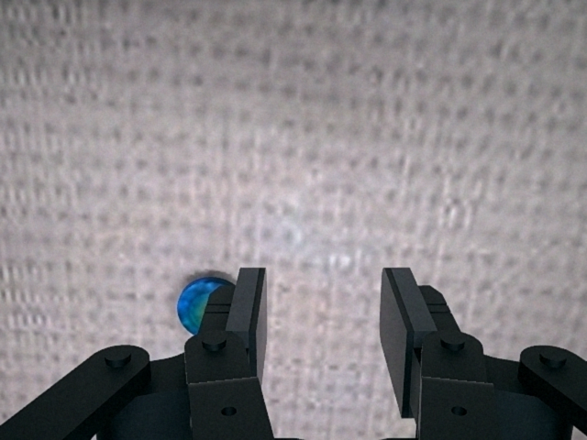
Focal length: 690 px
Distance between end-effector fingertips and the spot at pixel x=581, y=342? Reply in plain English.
The distance separating the spot at pixel x=581, y=342 from the fingertips is 15.7cm.
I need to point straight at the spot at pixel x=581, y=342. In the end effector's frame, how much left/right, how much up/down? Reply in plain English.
The alignment correction needed for the spot at pixel x=581, y=342 in the end effector's frame is 11.1cm right and 6.2cm down.
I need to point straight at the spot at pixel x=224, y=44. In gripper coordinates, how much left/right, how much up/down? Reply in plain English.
The in-plane displacement from the gripper axis to the spot at pixel x=224, y=44 amounts to 3.2cm left and 5.9cm up.
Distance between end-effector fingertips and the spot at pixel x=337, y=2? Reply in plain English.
The distance separating the spot at pixel x=337, y=2 from the fingertips is 11.3cm.
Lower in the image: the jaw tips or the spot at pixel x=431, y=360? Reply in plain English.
The spot at pixel x=431, y=360 is lower in the image.
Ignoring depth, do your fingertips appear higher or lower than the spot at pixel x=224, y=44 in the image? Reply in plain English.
The fingertips are lower in the image.
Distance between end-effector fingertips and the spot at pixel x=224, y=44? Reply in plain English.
The distance separating the spot at pixel x=224, y=44 from the fingertips is 11.0cm.
